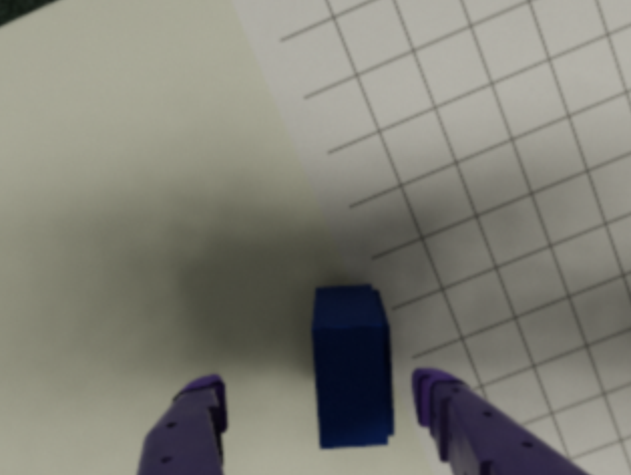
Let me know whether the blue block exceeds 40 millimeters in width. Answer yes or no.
No
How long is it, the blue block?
About 42 millimeters
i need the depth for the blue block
About 110 millimeters
